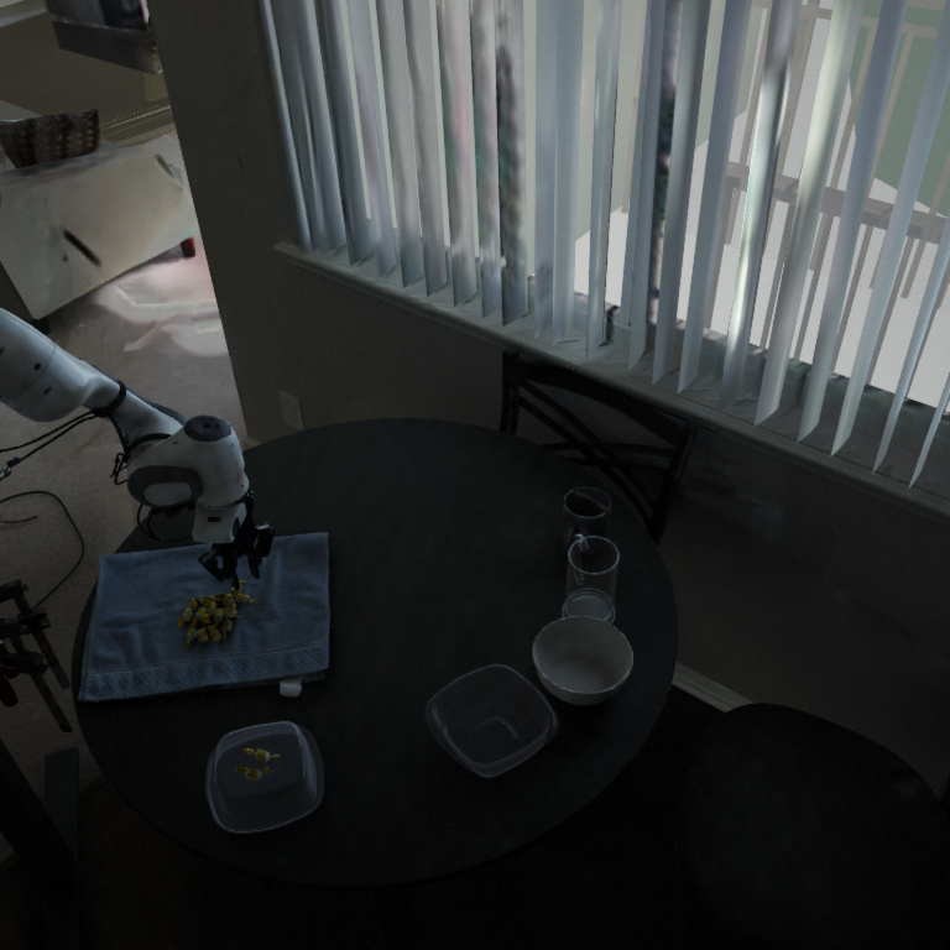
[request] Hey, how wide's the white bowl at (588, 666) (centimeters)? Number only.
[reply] 16
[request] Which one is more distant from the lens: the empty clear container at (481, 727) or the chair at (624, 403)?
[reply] chair
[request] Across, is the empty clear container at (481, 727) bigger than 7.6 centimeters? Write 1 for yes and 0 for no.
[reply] 1
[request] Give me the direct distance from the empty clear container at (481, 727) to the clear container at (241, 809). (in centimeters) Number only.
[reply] 39
